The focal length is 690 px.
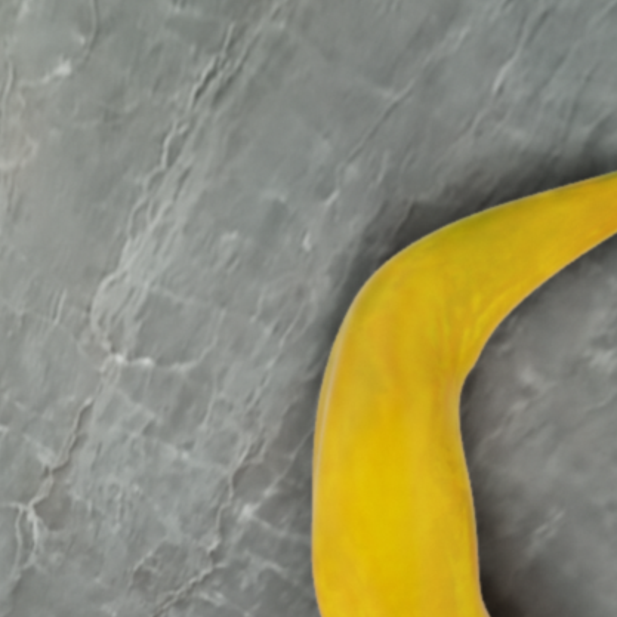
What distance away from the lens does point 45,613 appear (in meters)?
0.189

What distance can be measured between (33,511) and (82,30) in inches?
5.23

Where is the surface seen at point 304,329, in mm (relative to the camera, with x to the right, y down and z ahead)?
(-1, 5, 171)

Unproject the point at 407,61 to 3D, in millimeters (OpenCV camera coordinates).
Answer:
(23, -57, 165)

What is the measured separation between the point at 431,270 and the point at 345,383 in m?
0.028

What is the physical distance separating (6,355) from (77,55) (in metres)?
0.085

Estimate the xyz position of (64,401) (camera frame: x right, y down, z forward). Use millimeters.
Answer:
(-68, 26, 188)

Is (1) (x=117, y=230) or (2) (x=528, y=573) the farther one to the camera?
(1) (x=117, y=230)

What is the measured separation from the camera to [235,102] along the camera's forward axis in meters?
0.176

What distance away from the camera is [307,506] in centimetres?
17.0

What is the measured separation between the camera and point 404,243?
16.5 centimetres

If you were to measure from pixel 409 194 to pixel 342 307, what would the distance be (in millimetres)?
31

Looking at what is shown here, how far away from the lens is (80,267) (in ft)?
0.612

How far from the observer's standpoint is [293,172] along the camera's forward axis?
172mm

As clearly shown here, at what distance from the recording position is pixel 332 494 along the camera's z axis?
13.2cm

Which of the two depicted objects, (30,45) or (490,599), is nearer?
(490,599)

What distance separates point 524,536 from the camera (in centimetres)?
15.7

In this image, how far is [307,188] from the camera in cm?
17.1

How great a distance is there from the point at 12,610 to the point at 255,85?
16.2cm

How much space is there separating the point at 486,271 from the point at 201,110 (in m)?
0.086
